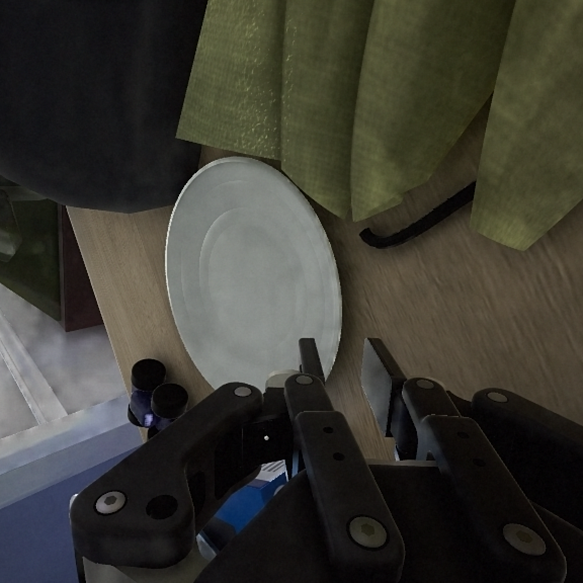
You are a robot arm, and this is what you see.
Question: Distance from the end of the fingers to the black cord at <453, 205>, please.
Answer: roughly 7.9 cm

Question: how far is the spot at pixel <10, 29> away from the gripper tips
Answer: roughly 23.4 cm

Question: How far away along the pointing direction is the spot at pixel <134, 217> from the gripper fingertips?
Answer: roughly 22.8 cm

